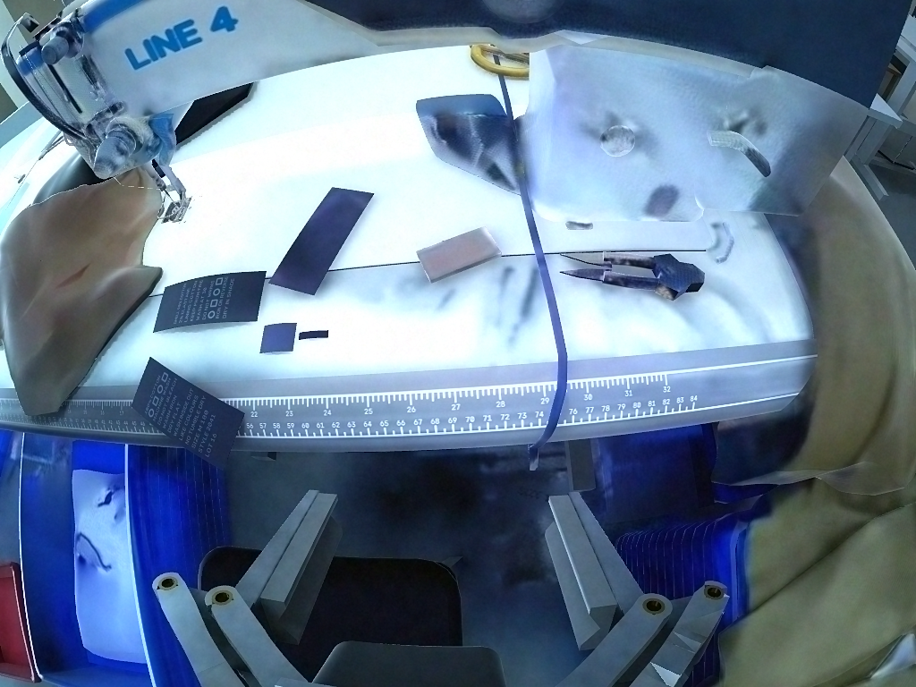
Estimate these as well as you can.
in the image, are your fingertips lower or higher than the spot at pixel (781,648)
Higher
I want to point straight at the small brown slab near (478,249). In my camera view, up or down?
Up
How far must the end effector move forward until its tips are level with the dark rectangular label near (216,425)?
6.4 cm
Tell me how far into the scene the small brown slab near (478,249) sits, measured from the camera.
26.7 cm
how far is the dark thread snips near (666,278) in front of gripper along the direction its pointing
9.0 cm
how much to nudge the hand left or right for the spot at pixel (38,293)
38.6 cm to the left
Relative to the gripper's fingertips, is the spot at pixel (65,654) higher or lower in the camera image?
Lower
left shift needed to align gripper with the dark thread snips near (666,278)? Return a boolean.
False
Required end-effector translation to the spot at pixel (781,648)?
34.7 cm to the right, 27.1 cm down, 5.2 cm forward
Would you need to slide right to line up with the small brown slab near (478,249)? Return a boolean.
True
